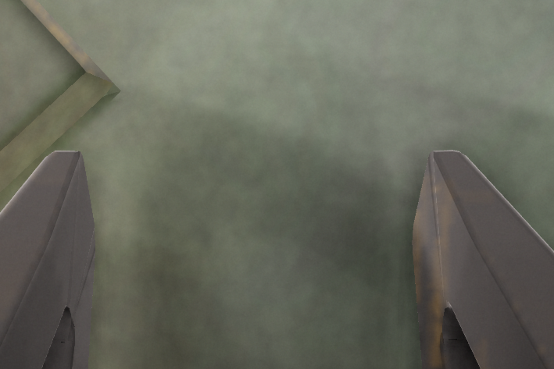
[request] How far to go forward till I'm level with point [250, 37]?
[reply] I'd say 23 mm.
